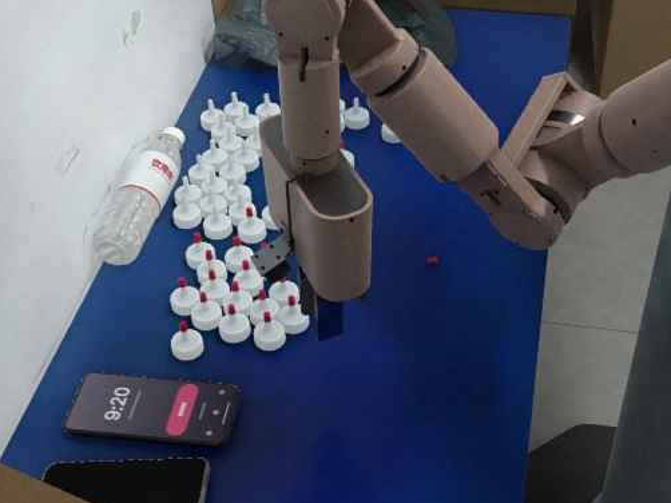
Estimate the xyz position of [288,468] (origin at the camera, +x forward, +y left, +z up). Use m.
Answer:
(0.989, 0.045, -0.208)

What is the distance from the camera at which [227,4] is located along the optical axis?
5.202ft

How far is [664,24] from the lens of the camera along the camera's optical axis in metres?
2.445

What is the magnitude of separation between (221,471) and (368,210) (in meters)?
0.326

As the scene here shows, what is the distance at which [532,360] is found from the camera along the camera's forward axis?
107.3 cm

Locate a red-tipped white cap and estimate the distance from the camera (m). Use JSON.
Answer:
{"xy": [276, 329], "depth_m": 1.102}

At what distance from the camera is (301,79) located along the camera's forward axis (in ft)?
2.573

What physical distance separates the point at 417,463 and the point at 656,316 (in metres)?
0.461

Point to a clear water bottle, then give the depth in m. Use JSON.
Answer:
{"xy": [108, 244], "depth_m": 1.179}

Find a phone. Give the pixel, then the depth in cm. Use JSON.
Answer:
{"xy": [127, 397], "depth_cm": 104.8}

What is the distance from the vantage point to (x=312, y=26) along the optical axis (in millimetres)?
761

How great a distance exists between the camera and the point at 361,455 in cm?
99.6

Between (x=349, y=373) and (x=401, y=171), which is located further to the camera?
(x=401, y=171)

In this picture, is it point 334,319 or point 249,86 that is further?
point 249,86

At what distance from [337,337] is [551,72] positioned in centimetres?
57.6

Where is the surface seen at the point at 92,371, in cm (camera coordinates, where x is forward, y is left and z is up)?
(109.2, 25.5, -12.6)

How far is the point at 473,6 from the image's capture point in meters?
1.602

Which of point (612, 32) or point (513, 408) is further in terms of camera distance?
point (612, 32)

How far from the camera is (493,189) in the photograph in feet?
2.872

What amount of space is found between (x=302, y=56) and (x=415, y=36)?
0.732 metres

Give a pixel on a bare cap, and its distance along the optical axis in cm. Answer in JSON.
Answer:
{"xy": [213, 222], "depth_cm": 123.2}
